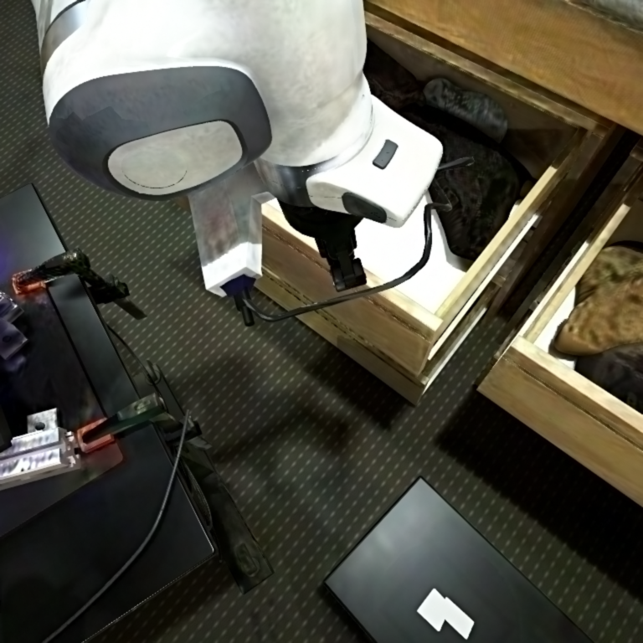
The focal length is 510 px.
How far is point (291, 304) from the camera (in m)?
1.347
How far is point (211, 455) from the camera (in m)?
1.325
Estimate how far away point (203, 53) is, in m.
0.235
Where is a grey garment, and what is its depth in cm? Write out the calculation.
Location: (480, 105)
Edge pixels: (427, 83), (507, 126)
Size in pixels = √((507 - 427)² + (126 - 83)²) = 91 px
True size ≈ 15.7 cm
Distance = focal length × true size / size in pixels = 510 × 15.7 / 91 = 88.0 cm
